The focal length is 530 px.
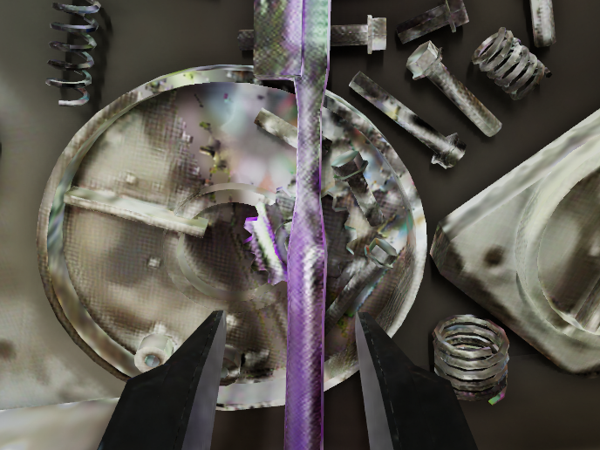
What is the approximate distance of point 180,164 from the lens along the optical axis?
0.154 metres

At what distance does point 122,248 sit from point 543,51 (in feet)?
0.447

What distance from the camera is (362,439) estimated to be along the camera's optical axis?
0.160 metres

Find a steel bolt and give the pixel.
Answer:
(376, 37)

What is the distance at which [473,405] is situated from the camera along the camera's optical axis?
0.547 feet

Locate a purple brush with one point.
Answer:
(301,2)

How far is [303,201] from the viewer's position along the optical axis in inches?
5.18

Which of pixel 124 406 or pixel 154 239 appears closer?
pixel 124 406

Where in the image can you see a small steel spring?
(75, 49)

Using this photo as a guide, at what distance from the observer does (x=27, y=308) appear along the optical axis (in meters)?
0.177

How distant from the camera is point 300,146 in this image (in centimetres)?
13.1

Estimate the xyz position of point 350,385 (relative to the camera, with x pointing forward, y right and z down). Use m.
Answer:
(0.183, 0.017, 0.055)

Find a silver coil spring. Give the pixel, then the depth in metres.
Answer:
(470,352), 0.157 metres

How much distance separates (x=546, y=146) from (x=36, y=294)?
0.168 m

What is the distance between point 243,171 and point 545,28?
0.294 feet

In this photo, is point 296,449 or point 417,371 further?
point 296,449

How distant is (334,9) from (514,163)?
0.070 m

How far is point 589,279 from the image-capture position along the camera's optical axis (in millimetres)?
157

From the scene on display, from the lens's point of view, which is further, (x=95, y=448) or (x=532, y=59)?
(x=95, y=448)

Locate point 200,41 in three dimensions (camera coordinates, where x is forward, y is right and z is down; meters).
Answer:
(0.144, -0.027, -0.050)

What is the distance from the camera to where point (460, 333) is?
0.182 m
